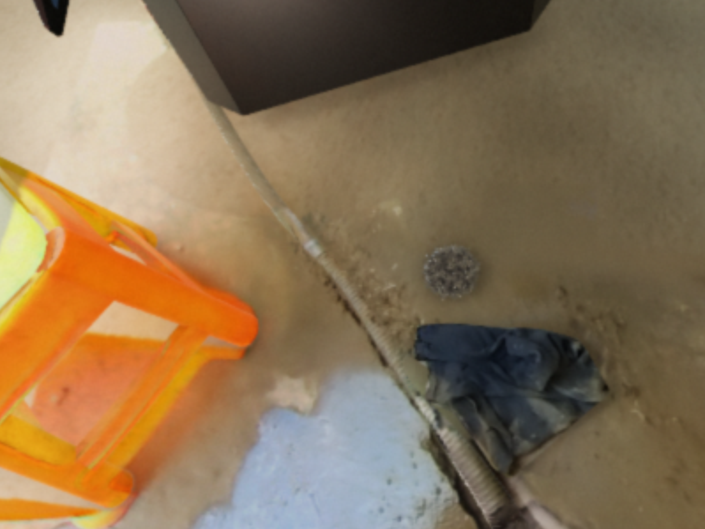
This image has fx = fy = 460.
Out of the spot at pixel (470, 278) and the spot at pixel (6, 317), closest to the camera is the spot at pixel (6, 317).
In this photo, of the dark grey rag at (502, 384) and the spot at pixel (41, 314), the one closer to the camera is the spot at pixel (41, 314).
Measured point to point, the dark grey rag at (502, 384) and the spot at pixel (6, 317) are 49 cm apart.
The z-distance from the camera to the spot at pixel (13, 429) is 44 cm.
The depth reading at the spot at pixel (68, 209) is 51 cm.
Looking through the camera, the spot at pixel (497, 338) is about 54 cm away.
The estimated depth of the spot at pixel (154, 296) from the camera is 48 cm.
